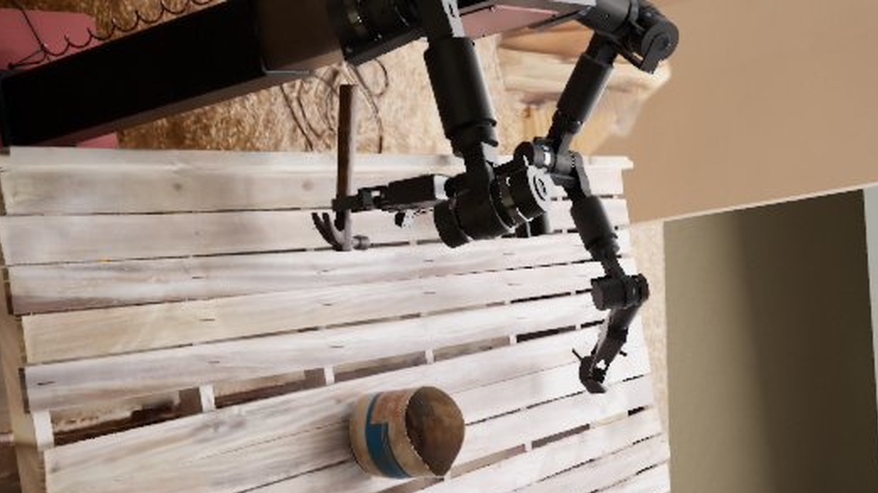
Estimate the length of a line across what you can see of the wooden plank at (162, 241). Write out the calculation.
True size ≈ 7.0 cm
Endpoints: (162, 214), (163, 257)
Size in pixels = √((163 - 162)² + (257 - 214)²) = 43 px
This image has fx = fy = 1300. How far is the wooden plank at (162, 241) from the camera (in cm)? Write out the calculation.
Depth = focal length × true size / size in pixels = 1300 × 7.0 / 43 = 211.6 cm
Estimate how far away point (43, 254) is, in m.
1.858
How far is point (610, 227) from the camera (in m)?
2.629
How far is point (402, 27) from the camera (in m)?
1.803
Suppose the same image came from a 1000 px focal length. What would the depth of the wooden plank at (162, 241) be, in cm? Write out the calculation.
Depth = focal length × true size / size in pixels = 1000 × 7.0 / 43 = 162.8 cm
